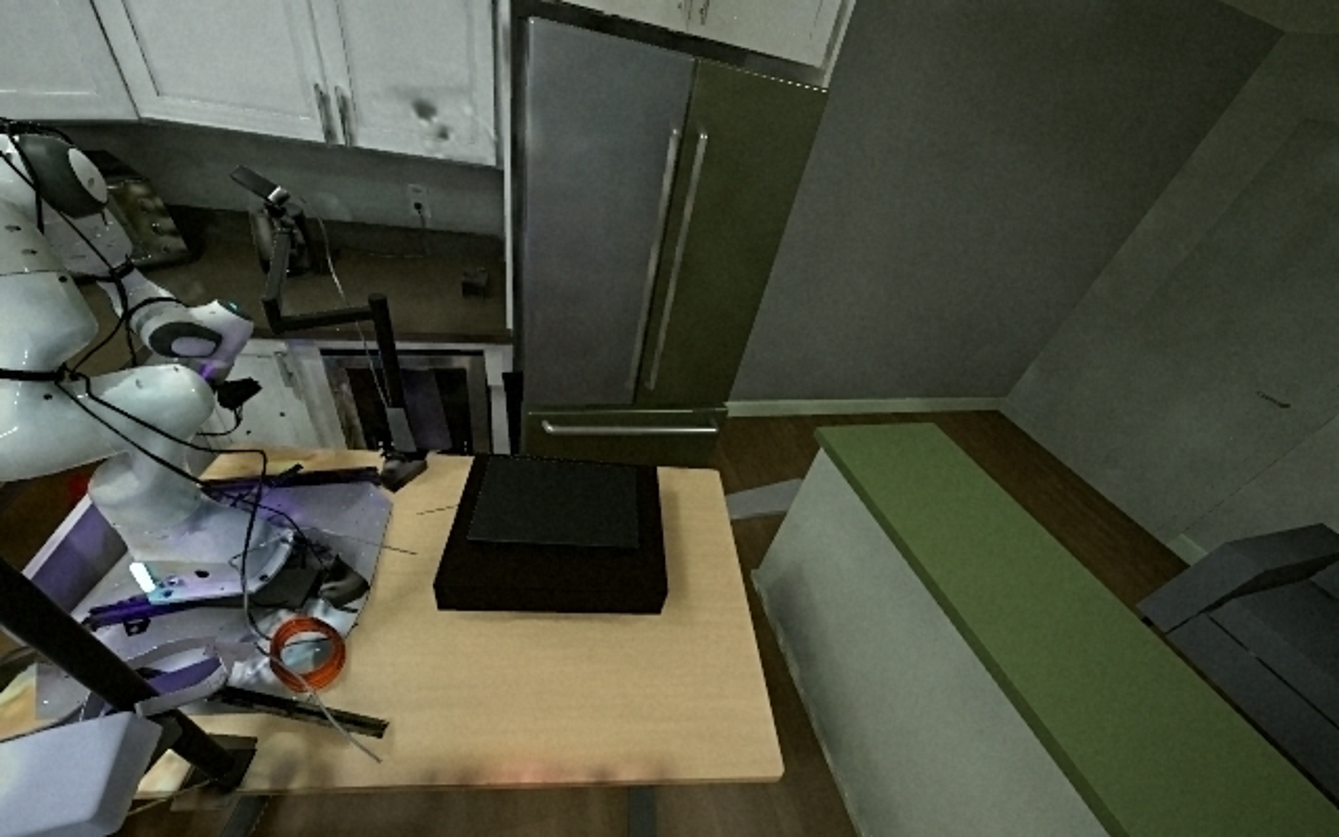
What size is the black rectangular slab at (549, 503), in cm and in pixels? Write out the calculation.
Physical size: about 34.0 cm
Edges: (477, 500), (635, 507)
Size in the image = sqrt((635 - 477)^2 + (507 - 500)^2) = 158 px
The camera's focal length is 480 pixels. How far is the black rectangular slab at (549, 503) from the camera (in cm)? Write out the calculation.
Depth = focal length * physical size / size in the image = 480 * 34.0 / 158 = 103.3 cm
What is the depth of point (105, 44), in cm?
121.1
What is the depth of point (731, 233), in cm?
156.8
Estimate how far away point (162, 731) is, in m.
0.53
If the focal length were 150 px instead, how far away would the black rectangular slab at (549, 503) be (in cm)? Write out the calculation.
Depth = focal length * physical size / size in the image = 150 * 34.0 / 158 = 32.3 cm
